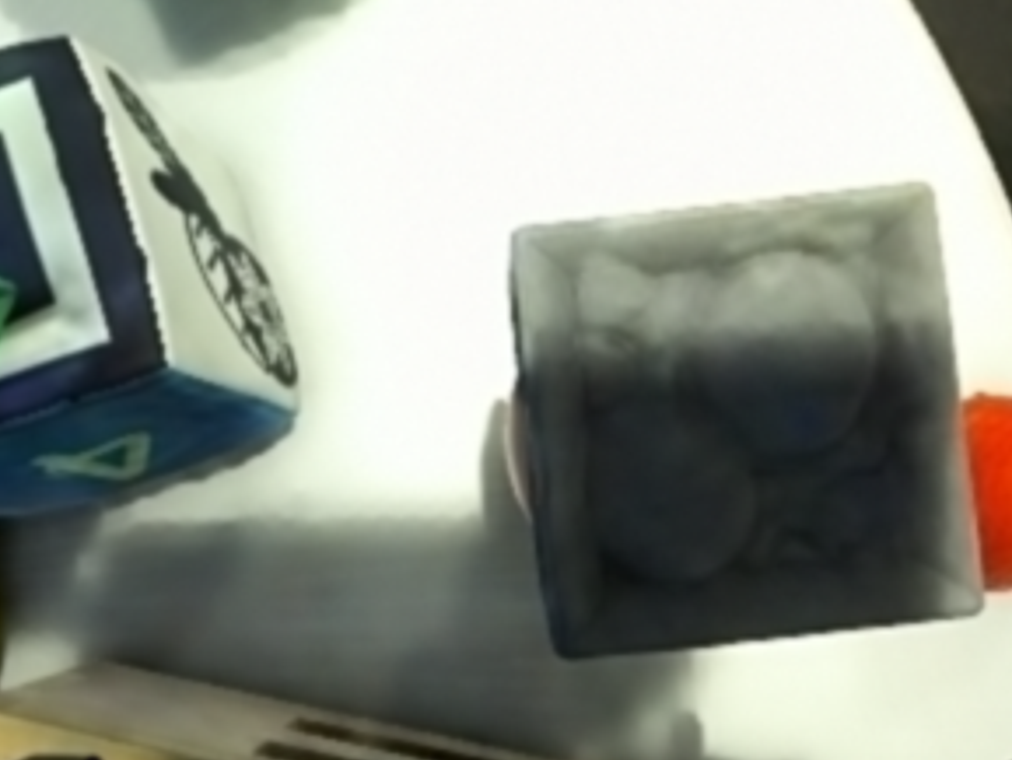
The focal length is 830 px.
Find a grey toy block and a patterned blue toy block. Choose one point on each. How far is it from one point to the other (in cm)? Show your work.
Grey toy block: at (670, 394), depth ≈ 10.5 cm
Patterned blue toy block: at (141, 292), depth ≈ 15.9 cm
Offset in the image plane ≈ 9.4 cm
Depth offset = 15.9 - 10.5 = 5.4 cm
Total distance = √(offset in the image plane² + depth offset²) = √(9.4² + 5.4²) = 10.8 cm
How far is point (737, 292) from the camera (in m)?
0.103
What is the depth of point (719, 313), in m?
0.104
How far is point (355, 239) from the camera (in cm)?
23.9
